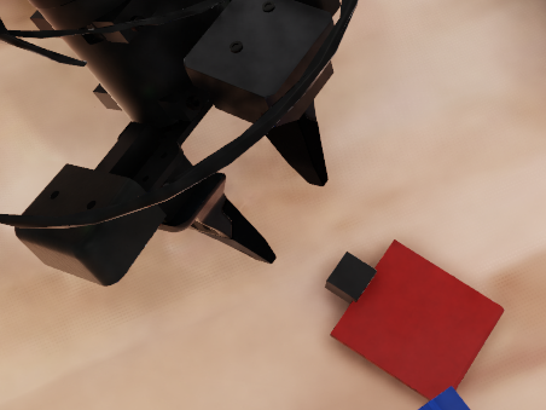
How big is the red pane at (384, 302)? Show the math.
Physical size ≈ 7.6 cm
Edges: (333, 270), (474, 359)
Size in the image = √((474 - 333)² + (359 - 270)²) = 167 px
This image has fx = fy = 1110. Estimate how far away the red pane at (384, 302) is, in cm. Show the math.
Distance = focal length × physical size / size in the image = 1110 × 7.6 / 167 = 50.5 cm
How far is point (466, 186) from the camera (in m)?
0.547
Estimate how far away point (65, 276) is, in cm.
52.8
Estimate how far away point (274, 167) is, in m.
0.553
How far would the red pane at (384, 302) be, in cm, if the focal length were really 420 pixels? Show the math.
Distance = focal length × physical size / size in the image = 420 × 7.6 / 167 = 19.1 cm
